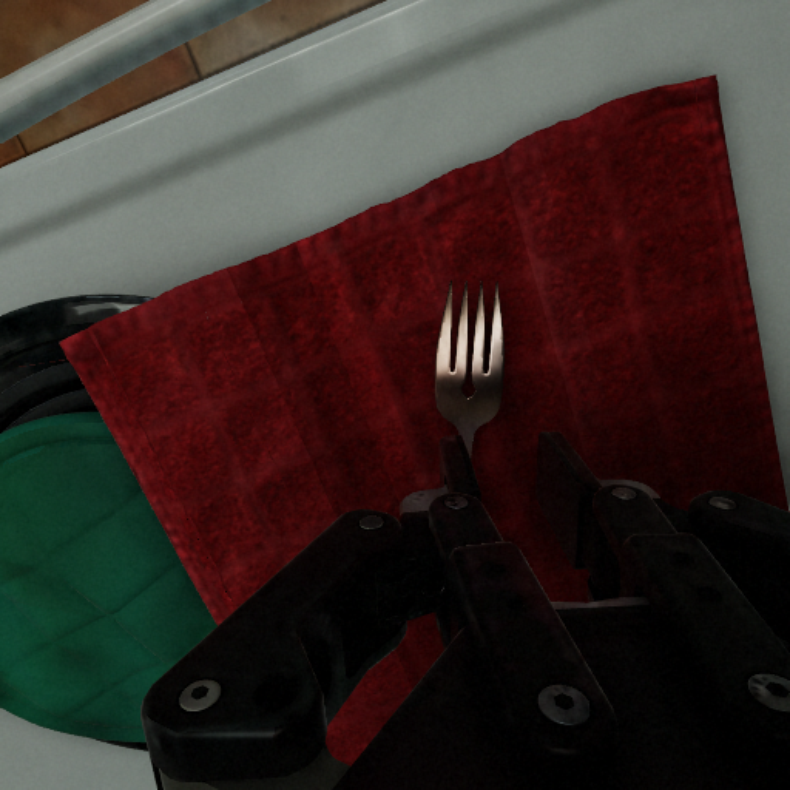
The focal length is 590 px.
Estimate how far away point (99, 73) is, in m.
0.27
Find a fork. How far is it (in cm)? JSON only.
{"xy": [486, 405], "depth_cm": 22.6}
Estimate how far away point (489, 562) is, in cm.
9.5
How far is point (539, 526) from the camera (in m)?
0.26
